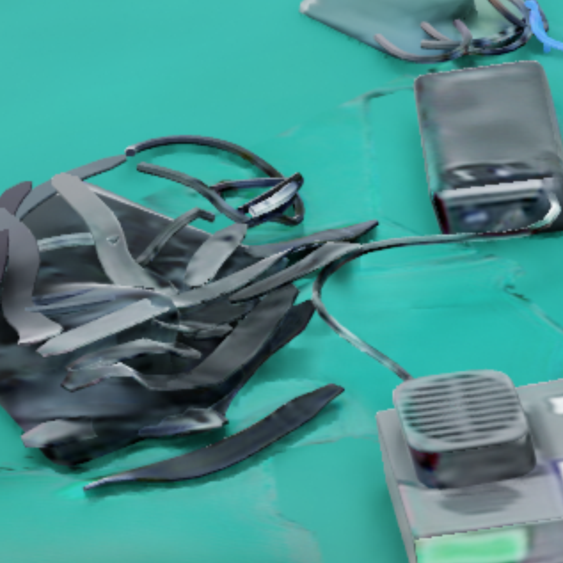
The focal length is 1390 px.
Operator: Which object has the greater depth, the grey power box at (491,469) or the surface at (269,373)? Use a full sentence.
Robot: In terms of distance to the camera, between the grey power box at (491,469) and the surface at (269,373) the larger belongs to the surface at (269,373).
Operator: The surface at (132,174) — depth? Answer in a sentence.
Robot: The distance from the camera to the surface at (132,174) comes out to 757mm.
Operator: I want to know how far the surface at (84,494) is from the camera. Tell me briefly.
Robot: The surface at (84,494) appears at a camera distance of 515mm.
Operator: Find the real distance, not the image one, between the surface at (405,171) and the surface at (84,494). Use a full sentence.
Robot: As the crow flies, the surface at (405,171) to the surface at (84,494) is 280mm.
